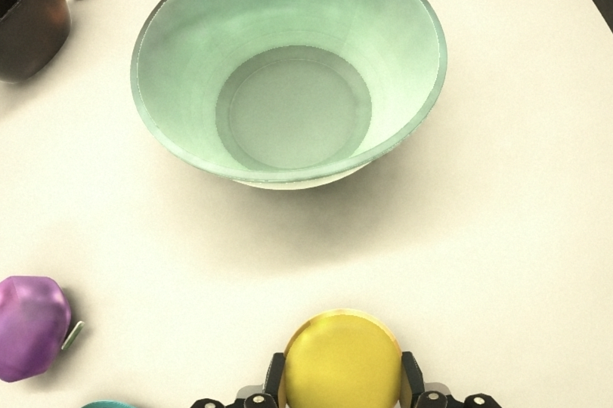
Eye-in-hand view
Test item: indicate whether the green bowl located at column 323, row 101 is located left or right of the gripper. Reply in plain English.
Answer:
It's left for the green bowl.
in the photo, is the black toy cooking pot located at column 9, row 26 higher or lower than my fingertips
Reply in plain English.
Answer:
In the photo, the black toy cooking pot located at column 9, row 26 appears higher than the fingertips.
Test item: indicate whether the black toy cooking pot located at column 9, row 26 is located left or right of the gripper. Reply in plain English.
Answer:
It's left for the black toy cooking pot located at column 9, row 26.
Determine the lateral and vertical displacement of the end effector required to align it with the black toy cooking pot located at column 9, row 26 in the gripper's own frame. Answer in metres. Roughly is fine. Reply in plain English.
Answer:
The in-plane displacement from the gripper axis to the black toy cooking pot located at column 9, row 26 amounts to 0.26 m left and 0.23 m up.
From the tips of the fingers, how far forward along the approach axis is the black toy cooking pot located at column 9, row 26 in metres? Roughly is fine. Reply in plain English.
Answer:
Looks like 0.06 m.
